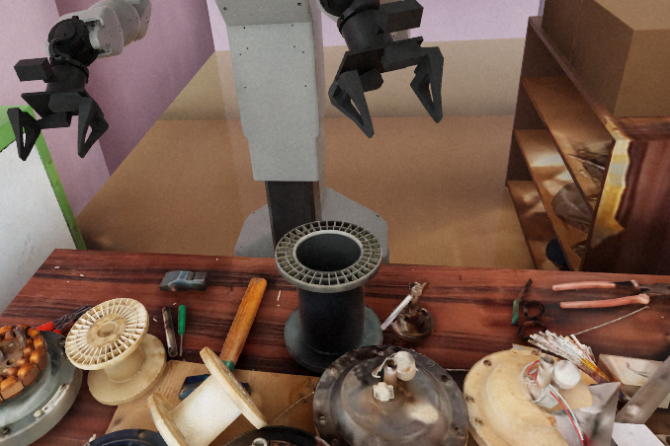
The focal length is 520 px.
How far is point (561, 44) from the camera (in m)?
1.68
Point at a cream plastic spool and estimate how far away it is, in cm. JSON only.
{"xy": [207, 406], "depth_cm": 62.9}
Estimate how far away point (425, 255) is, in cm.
208.4
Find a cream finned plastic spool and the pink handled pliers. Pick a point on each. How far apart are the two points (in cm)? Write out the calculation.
Cream finned plastic spool: at (100, 348), depth ≈ 74.2 cm
Pink handled pliers: at (667, 292), depth ≈ 82.9 cm
Offset in the image plane ≈ 87.5 cm
Depth offset = 82.9 − 74.2 = 8.7 cm
Total distance = √(offset in the image plane² + depth offset²) = √(87.5² + 8.7²) = 87.9 cm
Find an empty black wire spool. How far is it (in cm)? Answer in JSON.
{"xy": [333, 299], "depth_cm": 73.3}
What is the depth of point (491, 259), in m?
2.03
